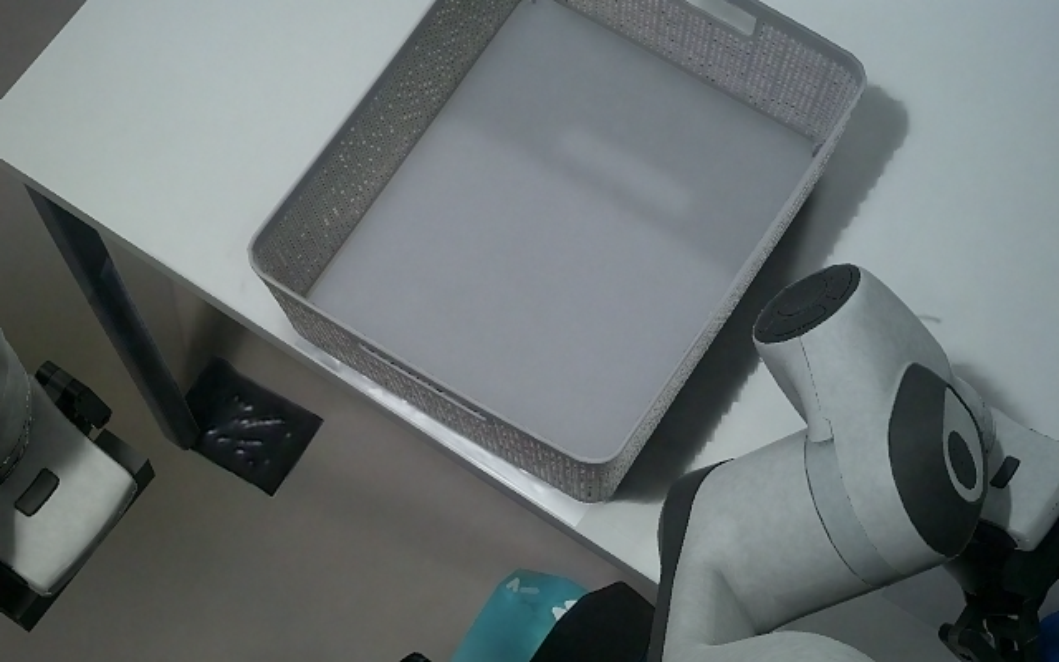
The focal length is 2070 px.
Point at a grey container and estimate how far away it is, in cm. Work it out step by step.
Pixel: (553, 293)
Edge pixels: (380, 66), (737, 301)
Apparent span = sqrt((737 - 380)^2 + (301 - 66)^2) = 427 px
Physical span ≈ 28.9 cm
Distance = focal length * physical span / apparent span = 2070 * 28.9 / 427 = 140.1 cm
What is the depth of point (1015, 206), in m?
1.47
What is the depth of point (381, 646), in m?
2.12
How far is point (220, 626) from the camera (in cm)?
213.1
